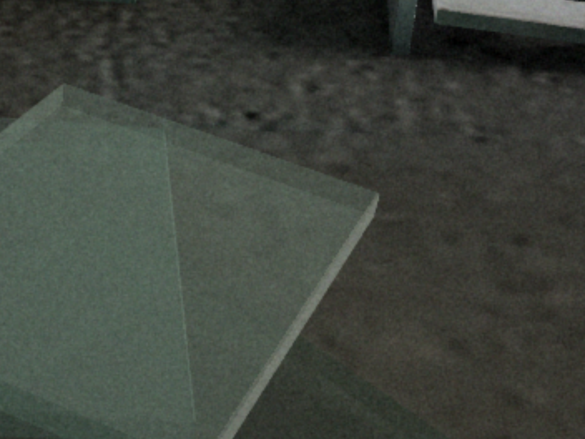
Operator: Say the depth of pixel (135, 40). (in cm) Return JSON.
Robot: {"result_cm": 26.5}
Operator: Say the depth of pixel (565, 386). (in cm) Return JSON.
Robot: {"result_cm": 18.3}
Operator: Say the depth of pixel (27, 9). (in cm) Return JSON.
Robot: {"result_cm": 27.4}
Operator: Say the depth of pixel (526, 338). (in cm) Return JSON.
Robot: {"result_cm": 19.1}
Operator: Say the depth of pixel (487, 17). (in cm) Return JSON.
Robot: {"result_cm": 26.3}
